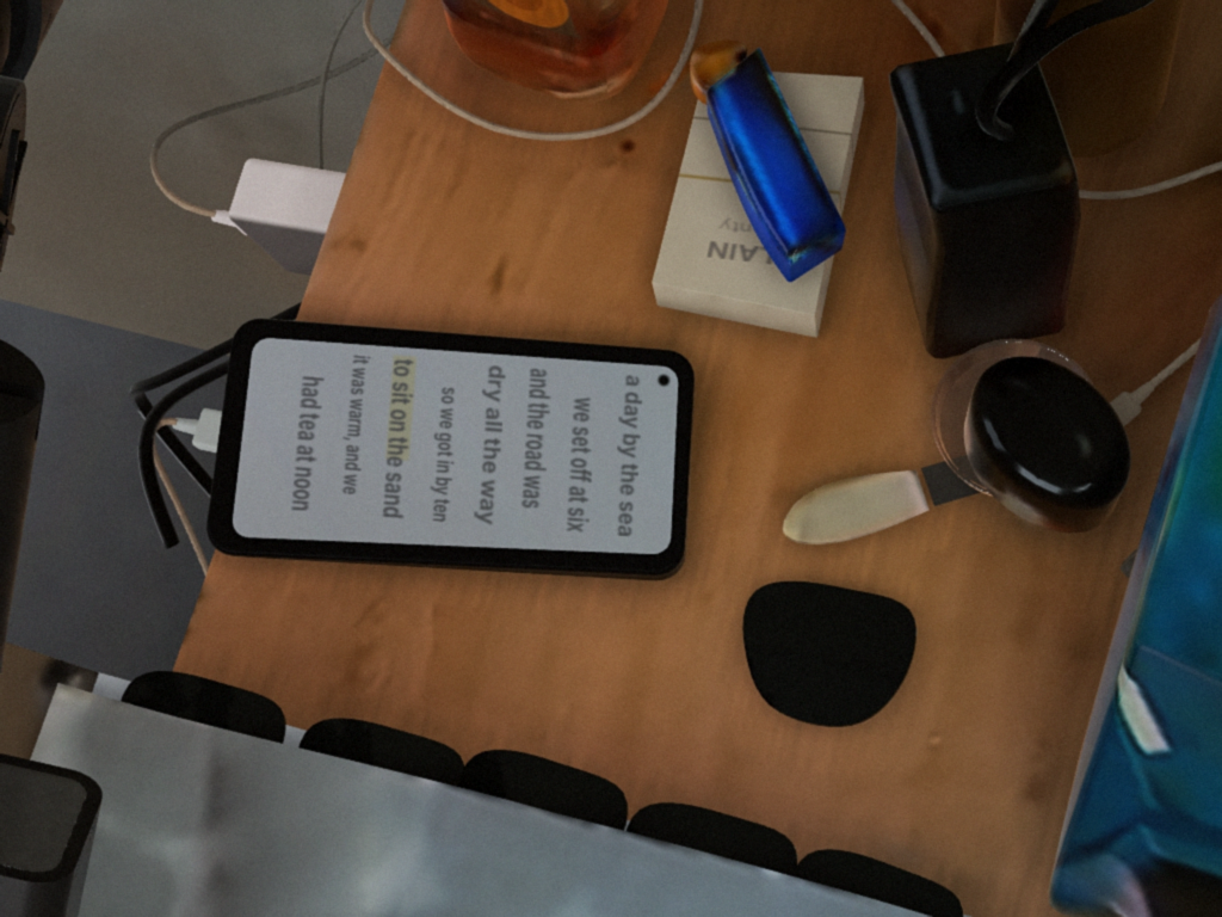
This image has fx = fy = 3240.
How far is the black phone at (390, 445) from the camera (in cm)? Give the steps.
True span ≈ 16.2 cm
Opposite edges: (218, 435), (690, 463)
Apparent span = √((690 − 218)² + (463 − 435)²) = 473 px
Distance = focal length × true span / apparent span = 3240 × 16.2 / 473 = 111.0 cm
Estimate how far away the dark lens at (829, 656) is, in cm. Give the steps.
True span ≈ 5.5 cm
Opposite edges: (743, 639), (908, 672)
Apparent span = √((908 − 743)² + (672 − 639)²) = 168 px
Distance = focal length × true span / apparent span = 3240 × 5.5 / 168 = 106.1 cm
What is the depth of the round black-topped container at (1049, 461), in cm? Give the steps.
True span ≈ 5.7 cm
Opposite edges: (969, 405), (1126, 483)
Apparent span = √((1126 − 969)² + (483 − 405)²) = 175 px
Distance = focal length × true span / apparent span = 3240 × 5.7 / 175 = 105.5 cm
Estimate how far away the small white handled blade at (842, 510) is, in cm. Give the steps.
True span ≈ 4.9 cm
Opposite edges: (782, 531), (921, 484)
Apparent span = √((921 − 782)² + (531 − 484)²) = 147 px
Distance = focal length × true span / apparent span = 3240 × 4.9 / 147 = 108.0 cm
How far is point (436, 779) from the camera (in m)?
1.005
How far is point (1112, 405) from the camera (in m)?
1.083
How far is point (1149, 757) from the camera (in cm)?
95.6
